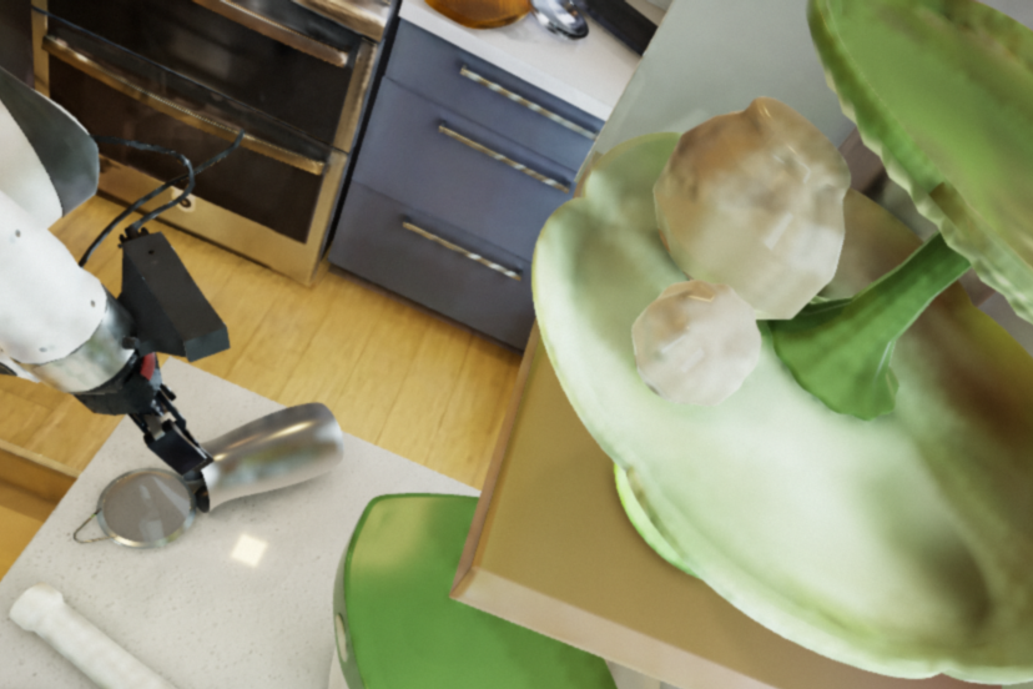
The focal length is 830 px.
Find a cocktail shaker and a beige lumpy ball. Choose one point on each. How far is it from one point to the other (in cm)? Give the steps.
Cocktail shaker: at (298, 457), depth ≈ 91.2 cm
Beige lumpy ball: at (741, 211), depth ≈ 34.0 cm
Gap across the image ≈ 37.4 cm
Depth gap = 91.2 - 34.0 = 57.2 cm
Straight-line distance = √(gap across the image² + depth gap²) = √(37.4² + 57.2²) = 68.3 cm
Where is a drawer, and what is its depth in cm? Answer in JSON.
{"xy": [443, 171], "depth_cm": 204.5}
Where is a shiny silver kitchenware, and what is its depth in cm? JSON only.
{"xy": [555, 18], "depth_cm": 194.5}
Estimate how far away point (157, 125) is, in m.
2.007
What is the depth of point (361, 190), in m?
2.131
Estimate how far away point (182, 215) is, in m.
2.199
